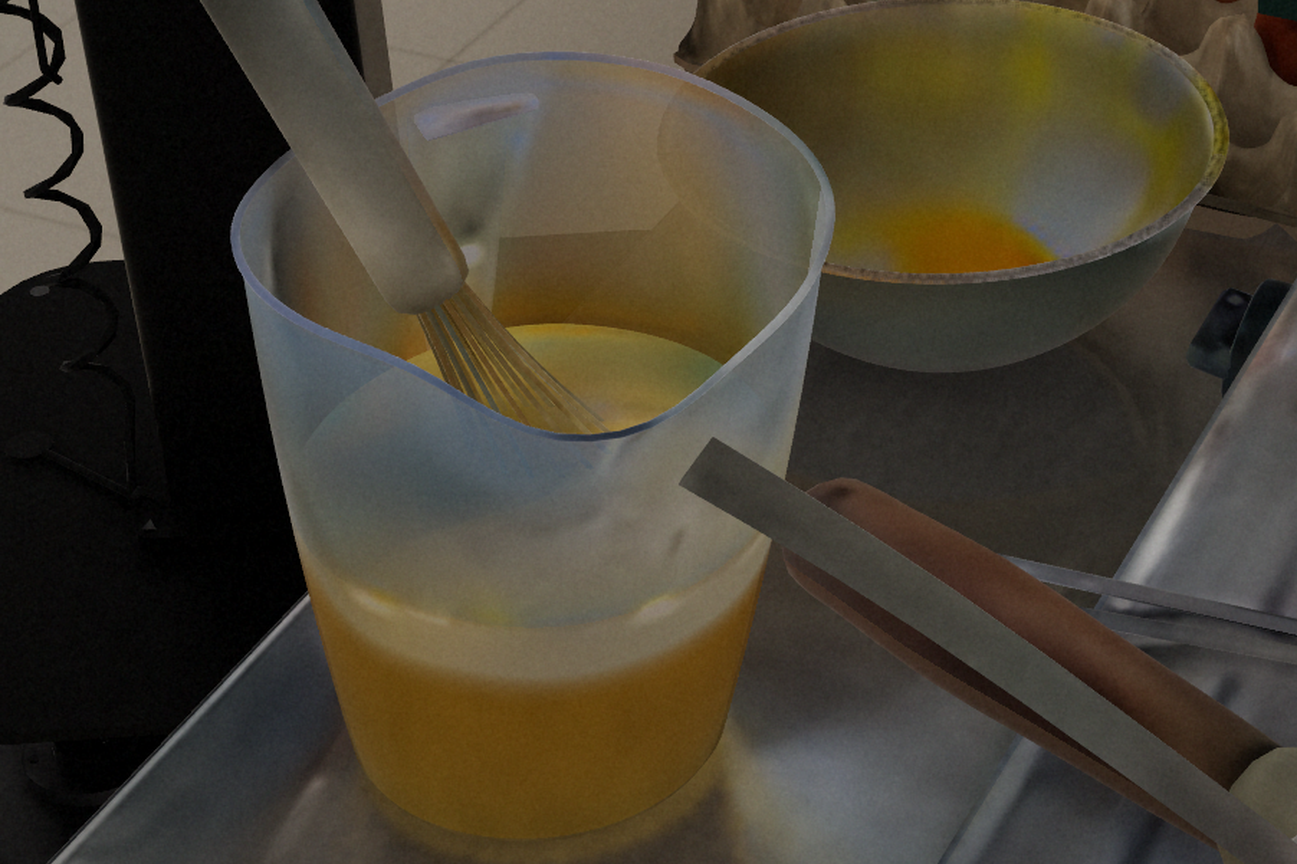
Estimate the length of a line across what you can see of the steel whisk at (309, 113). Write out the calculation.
Physical size ≈ 2.5 cm
Edges: (281, 132), (362, 79)
Size in pixels = sqrt((362 - 281)^2 + (132 - 79)^2) = 97 px
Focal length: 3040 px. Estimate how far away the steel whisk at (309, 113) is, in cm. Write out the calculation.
Depth = focal length * physical size / size in pixels = 3040 * 2.5 / 97 = 78.4 cm
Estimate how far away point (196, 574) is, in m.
1.692
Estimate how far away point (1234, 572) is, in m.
0.745
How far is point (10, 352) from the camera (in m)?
1.880
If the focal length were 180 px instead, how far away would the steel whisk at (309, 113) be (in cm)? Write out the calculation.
Depth = focal length * physical size / size in pixels = 180 * 2.5 / 97 = 4.6 cm
